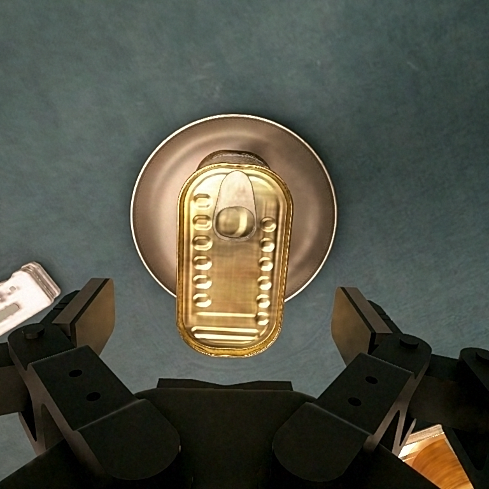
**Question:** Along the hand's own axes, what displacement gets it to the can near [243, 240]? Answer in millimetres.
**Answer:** I'd say 8 mm right, 14 mm up and 32 mm forward.

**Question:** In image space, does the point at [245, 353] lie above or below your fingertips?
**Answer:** The point at [245, 353] appears below the fingertips in the picture.

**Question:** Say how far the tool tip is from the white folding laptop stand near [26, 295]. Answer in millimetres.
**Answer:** The white folding laptop stand near [26, 295] is 183 mm away.

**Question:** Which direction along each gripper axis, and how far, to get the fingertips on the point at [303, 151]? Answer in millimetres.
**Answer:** 51 mm right, 50 mm up and 114 mm forward to reach the point at [303, 151].

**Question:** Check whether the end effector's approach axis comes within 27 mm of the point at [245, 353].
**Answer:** No.

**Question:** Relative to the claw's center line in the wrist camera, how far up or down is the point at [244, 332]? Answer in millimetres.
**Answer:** Shift 36 mm down to line up.

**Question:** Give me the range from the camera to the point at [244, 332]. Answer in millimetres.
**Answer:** Close to 199 mm.

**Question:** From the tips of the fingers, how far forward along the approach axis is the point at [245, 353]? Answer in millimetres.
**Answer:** 31 mm in the pointing direction.

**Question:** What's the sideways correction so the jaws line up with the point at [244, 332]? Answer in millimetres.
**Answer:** Something like 9 mm right.

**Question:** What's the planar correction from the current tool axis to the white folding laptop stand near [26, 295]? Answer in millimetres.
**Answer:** The sideways and vertical offset from the gripper's axis to the white folding laptop stand near [26, 295] is 140 mm left and 46 mm down.

